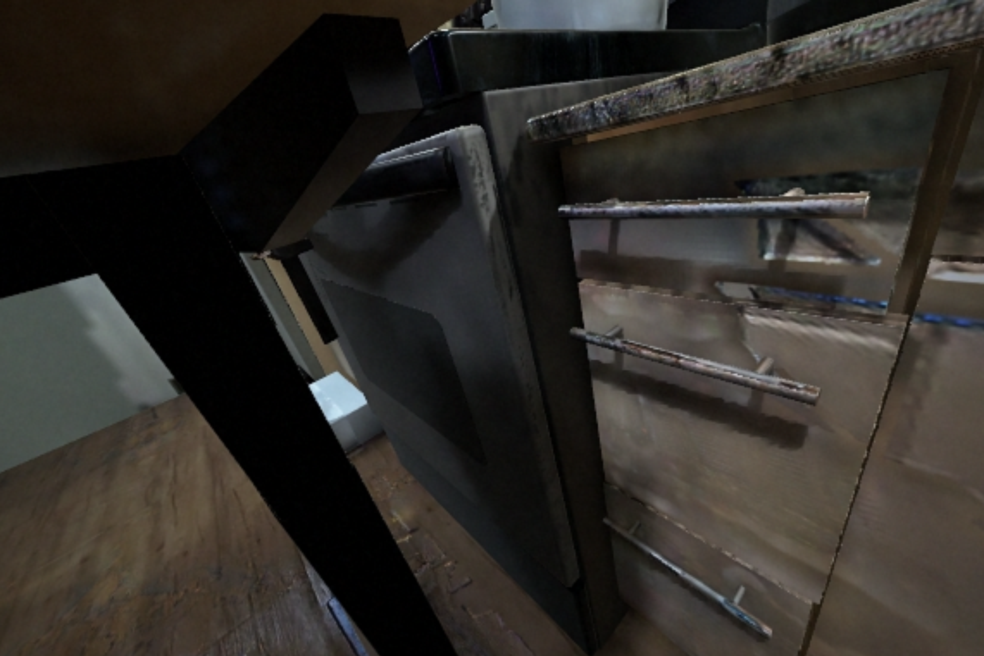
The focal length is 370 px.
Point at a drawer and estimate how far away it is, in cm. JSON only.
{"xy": [822, 243], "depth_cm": 22.4}
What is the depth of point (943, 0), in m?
0.139
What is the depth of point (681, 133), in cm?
25.4
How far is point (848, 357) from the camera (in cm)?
24.0
